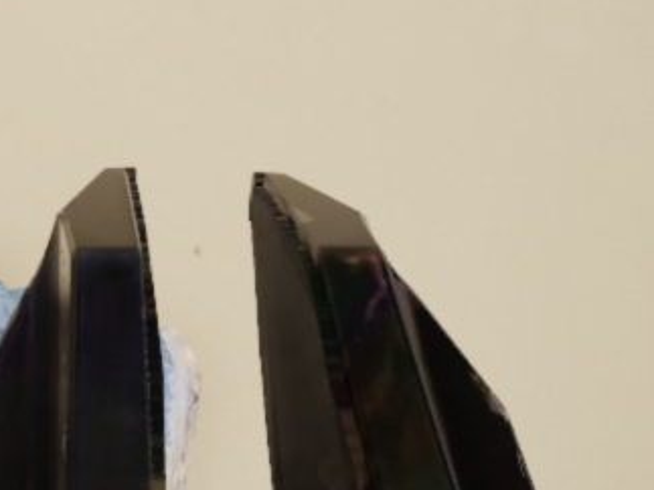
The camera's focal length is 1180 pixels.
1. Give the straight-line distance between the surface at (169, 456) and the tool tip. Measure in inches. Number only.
5.1
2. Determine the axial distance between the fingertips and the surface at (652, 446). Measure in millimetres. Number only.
204
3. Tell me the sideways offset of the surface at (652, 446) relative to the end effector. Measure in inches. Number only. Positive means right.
+8.2
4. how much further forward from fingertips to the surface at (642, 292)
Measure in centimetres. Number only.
25.1
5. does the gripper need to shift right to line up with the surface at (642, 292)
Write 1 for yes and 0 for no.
1
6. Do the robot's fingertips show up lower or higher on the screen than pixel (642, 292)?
higher
